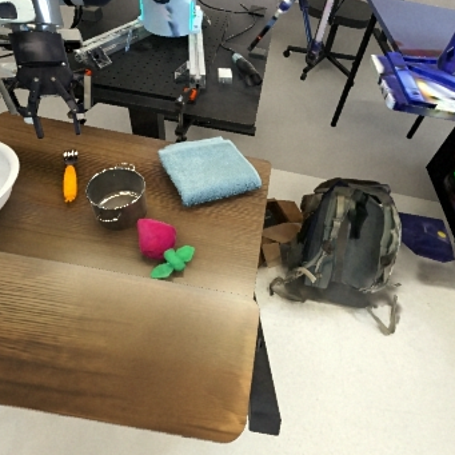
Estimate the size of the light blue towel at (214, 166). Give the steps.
Real span ≈ 16.8 cm
Edge pixels: (170, 178), (245, 158)
Span in the image = √((245 - 170)² + (178 - 158)²) = 78 px
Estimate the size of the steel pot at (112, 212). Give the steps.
Real span ≈ 11.4 cm
Edge pixels: (107, 169), (132, 227)
Span in the image = √((132 - 107)² + (227 - 169)²) = 63 px
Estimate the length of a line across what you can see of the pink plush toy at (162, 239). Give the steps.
Real span ≈ 9.3 cm
Edge pixels: (155, 220), (175, 269)
Span in the image = √((175 - 155)² + (269 - 220)²) = 53 px
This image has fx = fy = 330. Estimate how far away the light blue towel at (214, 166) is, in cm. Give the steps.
Depth = focal length · real span / span in the image = 330 · 16.8 / 78 = 71.1 cm
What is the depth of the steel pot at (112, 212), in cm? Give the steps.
Depth = focal length · real span / span in the image = 330 · 11.4 / 63 = 59.7 cm
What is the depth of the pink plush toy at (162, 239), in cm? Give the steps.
Depth = focal length · real span / span in the image = 330 · 9.3 / 53 = 57.9 cm
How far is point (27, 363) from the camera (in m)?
0.321
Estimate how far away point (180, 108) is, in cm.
75.3
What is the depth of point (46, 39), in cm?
52.1
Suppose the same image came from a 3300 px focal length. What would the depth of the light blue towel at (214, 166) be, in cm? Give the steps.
Depth = focal length · real span / span in the image = 3300 · 16.8 / 78 = 710.8 cm
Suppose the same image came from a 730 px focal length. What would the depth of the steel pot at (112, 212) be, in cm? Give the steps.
Depth = focal length · real span / span in the image = 730 · 11.4 / 63 = 132.1 cm
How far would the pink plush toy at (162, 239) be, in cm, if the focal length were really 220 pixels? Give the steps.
Depth = focal length · real span / span in the image = 220 · 9.3 / 53 = 38.6 cm
